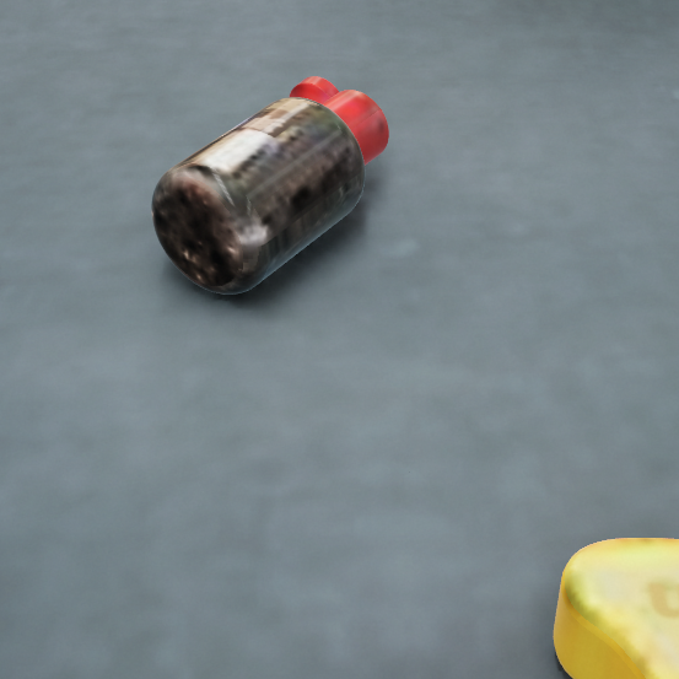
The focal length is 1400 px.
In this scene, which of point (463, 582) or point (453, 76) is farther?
point (453, 76)

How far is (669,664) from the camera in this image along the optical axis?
1.107ft

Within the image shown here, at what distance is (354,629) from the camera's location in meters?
0.383

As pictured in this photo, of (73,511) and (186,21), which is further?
(186,21)

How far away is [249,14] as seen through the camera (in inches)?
26.69

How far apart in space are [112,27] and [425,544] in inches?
14.06

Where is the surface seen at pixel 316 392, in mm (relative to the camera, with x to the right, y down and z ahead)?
(-8, 17, 460)

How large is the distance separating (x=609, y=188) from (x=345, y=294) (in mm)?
128

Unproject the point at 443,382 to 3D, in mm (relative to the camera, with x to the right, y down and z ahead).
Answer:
(35, 14, 464)

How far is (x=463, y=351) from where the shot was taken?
477 millimetres

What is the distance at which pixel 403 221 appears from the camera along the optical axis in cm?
53.8

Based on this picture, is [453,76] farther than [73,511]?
Yes

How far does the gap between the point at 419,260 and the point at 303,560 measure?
0.154 m

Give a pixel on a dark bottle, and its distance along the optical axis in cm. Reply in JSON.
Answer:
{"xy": [303, 143], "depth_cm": 49.3}

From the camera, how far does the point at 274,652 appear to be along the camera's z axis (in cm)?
37.6

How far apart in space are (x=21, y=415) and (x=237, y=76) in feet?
0.771

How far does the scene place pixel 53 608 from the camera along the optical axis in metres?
0.388

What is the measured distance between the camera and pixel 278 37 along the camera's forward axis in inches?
25.94
